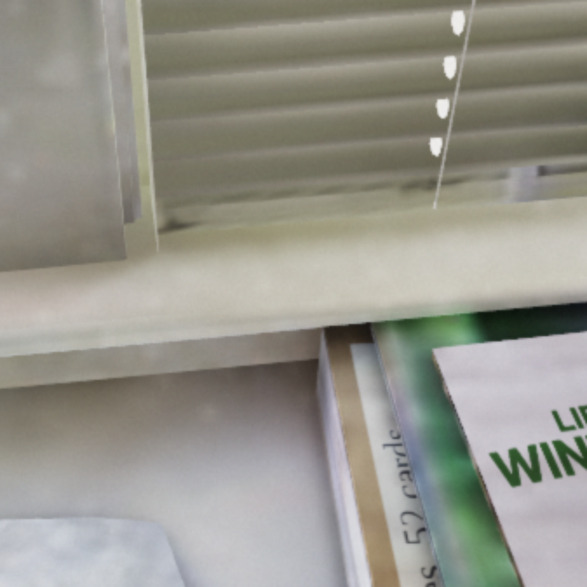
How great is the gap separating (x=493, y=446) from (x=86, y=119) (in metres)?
0.198

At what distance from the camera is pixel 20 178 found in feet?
1.334

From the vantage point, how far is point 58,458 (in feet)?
1.501

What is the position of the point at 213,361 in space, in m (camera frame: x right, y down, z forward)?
(-0.039, 0.033, 0.498)

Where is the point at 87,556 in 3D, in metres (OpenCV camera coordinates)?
(-0.082, 0.106, 0.404)

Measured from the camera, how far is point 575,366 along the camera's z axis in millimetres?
427

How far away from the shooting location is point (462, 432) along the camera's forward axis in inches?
15.86

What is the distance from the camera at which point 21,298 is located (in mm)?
427

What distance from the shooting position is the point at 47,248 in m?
0.434

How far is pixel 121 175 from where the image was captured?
44.6cm

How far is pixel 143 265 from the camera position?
0.445 m

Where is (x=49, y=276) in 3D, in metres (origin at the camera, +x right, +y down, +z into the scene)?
(-0.105, -0.008, 0.438)

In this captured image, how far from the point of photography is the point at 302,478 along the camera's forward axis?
45.7cm

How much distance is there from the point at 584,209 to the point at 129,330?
0.212m

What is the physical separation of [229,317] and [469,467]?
0.369 feet
